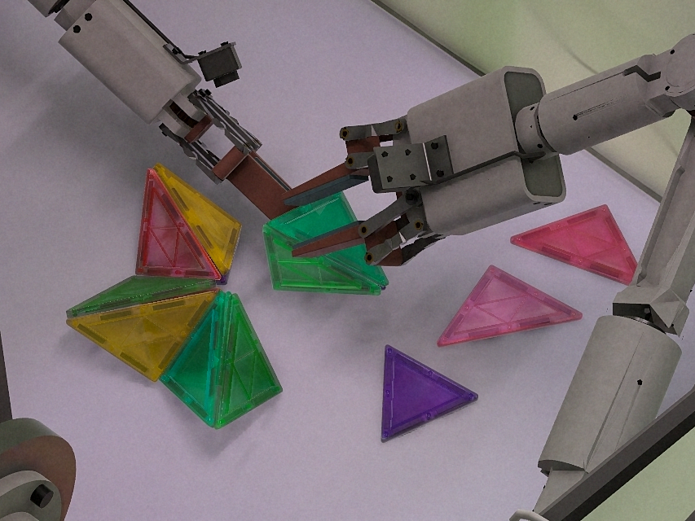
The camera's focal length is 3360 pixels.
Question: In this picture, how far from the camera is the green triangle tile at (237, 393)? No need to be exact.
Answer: 218 cm.

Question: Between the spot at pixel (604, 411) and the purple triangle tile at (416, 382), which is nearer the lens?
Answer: The spot at pixel (604, 411).

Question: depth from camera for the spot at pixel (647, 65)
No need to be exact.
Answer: 200 cm.

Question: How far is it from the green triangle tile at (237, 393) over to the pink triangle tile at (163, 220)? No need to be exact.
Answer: 14 cm.

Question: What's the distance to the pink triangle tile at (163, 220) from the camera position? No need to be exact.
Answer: 225 cm.

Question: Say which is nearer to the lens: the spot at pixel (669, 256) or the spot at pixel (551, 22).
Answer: The spot at pixel (669, 256).

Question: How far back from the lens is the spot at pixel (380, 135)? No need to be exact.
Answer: 216 cm.

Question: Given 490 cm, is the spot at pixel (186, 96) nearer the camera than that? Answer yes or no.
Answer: Yes.

